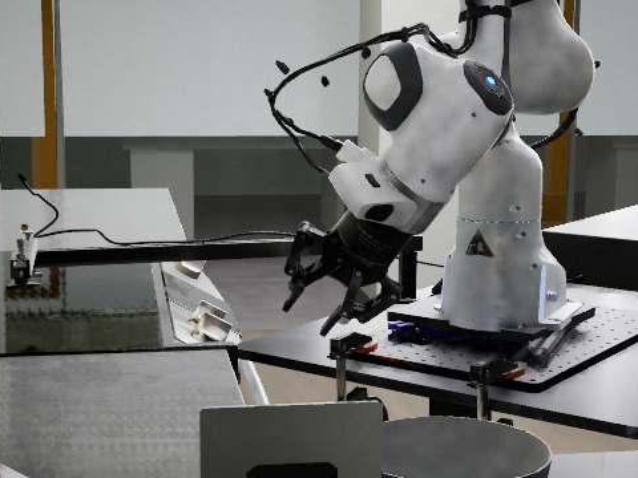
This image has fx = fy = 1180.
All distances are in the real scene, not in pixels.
range the spot at (120, 206) to the spot at (594, 461) - 1.99 m.
foreground pick, the spot at (173, 422) vs the spot at (120, 206) - The spot at (173, 422).
range to the spot at (542, 339) - 1.52 m.
depth at the spot at (594, 461) - 1.15 m.
sensor-to-spot at (128, 205) distance - 2.99 m.
d(the spot at (403, 33), the spot at (173, 422)) - 0.47 m.
the spot at (128, 205) to the spot at (542, 339) straight line - 1.68 m.
camera depth of the spot at (158, 412) - 1.29 m.
